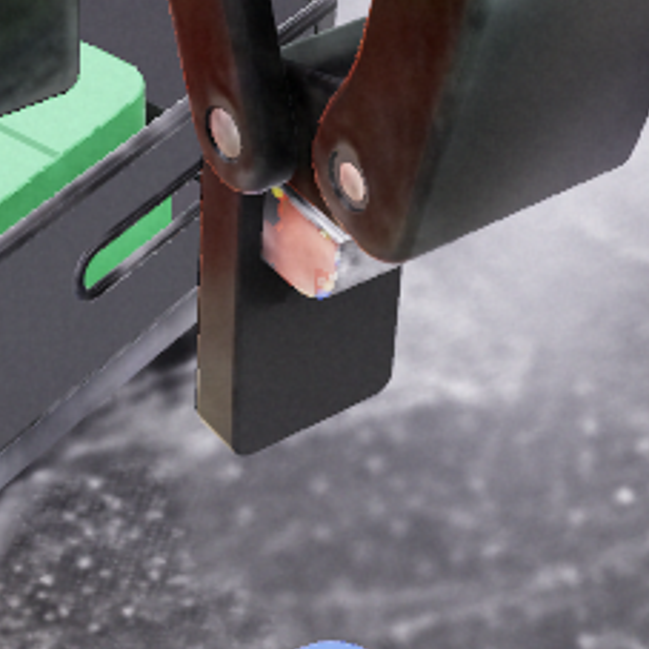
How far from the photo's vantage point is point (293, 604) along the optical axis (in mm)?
387

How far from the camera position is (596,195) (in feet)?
1.540

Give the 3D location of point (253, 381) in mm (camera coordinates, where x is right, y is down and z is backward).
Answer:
(-7, 6, -232)

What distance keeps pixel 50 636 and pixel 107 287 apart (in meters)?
0.063

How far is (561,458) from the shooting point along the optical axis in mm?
414

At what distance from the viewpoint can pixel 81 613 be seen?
384 millimetres

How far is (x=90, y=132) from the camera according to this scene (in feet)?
1.368

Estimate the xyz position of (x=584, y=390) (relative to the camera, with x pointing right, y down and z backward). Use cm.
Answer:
(4.9, 1.2, -42.7)

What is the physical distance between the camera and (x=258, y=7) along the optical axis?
0.199 meters

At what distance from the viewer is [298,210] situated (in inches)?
8.37

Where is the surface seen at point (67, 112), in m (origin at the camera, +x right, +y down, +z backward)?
(-0.048, -0.039, -0.421)

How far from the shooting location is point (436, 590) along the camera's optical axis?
390mm

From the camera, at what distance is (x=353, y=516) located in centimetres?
40.2
